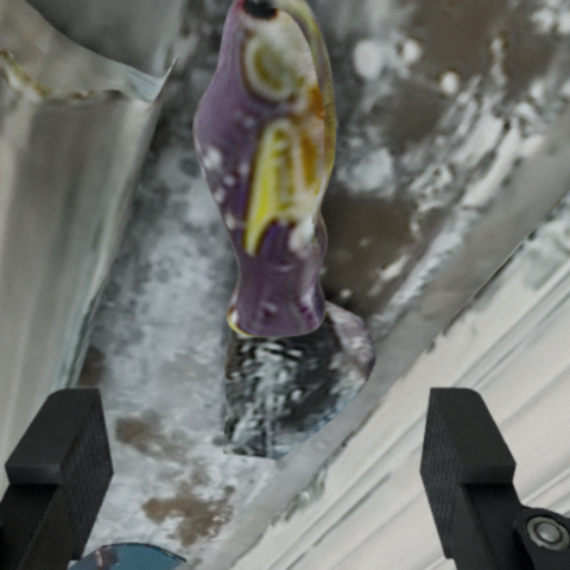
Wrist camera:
How far off is the purple handled scraper @ [290, 363] from whoever took this picture? Give it in metres. Answer in a sentence. Its depth is about 0.195 m.
quick check: pixel [462, 249] left or right of the tool tip
Tell me briefly. Right for pixel [462, 249].
How much space is there between your fingertips and pixel [246, 325]? Give it in metres. Tell me briefly. Estimated at 0.077 m.
